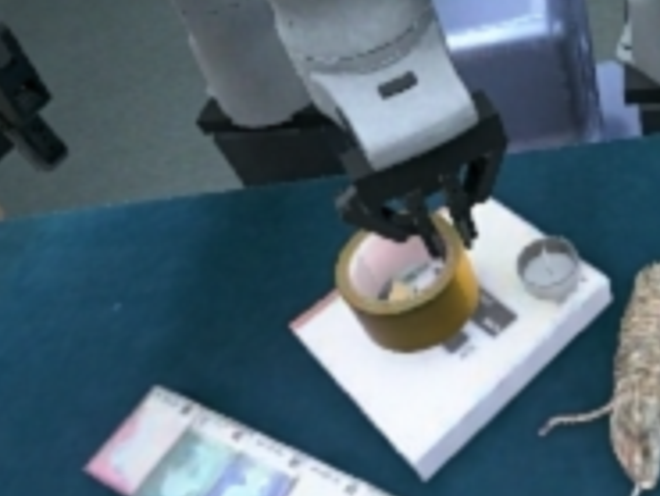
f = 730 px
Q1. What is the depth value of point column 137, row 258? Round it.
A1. roughly 84 centimeters

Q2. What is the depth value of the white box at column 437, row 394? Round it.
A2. roughly 55 centimeters

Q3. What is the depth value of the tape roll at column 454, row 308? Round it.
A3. roughly 56 centimeters

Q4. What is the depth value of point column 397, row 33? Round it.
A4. roughly 39 centimeters

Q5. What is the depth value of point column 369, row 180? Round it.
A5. roughly 41 centimeters

